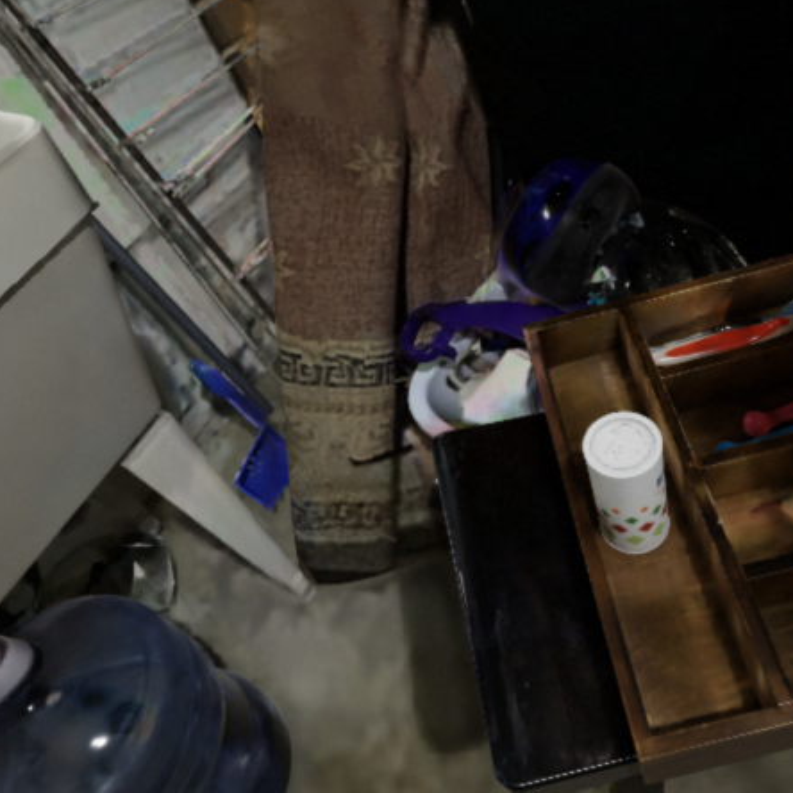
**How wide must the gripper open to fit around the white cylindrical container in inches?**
1.6 inches.

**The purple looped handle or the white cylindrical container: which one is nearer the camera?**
The white cylindrical container.

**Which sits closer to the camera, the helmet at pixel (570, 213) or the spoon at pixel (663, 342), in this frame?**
The spoon.

